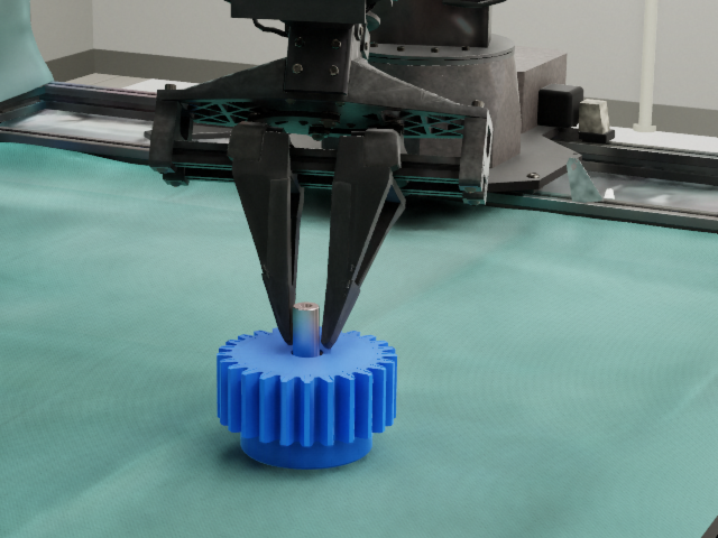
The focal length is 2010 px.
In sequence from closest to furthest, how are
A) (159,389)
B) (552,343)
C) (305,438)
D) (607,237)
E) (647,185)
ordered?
(305,438)
(159,389)
(552,343)
(607,237)
(647,185)

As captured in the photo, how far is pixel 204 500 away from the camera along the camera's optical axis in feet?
2.804

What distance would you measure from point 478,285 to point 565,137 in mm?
321

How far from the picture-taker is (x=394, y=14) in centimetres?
133.9

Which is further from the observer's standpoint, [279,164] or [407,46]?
[407,46]

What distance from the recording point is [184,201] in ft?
4.451

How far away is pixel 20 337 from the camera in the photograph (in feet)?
3.496

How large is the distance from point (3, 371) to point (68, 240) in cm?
25.4

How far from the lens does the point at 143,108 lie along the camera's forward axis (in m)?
1.619

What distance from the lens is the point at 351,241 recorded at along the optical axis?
88.8 cm

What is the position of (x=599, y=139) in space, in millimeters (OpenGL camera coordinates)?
(174, 94, -1454)

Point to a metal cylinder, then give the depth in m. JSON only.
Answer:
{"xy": [305, 339], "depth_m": 0.897}

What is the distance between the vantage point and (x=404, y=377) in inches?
39.86

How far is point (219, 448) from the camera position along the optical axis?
2.996ft

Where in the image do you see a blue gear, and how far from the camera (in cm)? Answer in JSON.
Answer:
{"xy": [333, 430], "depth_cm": 87.7}

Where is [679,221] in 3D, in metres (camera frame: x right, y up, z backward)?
(0.201, 0.030, -1.262)

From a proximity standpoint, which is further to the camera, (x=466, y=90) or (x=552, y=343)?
(x=466, y=90)

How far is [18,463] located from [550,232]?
0.485m

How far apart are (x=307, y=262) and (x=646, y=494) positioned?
0.393 m
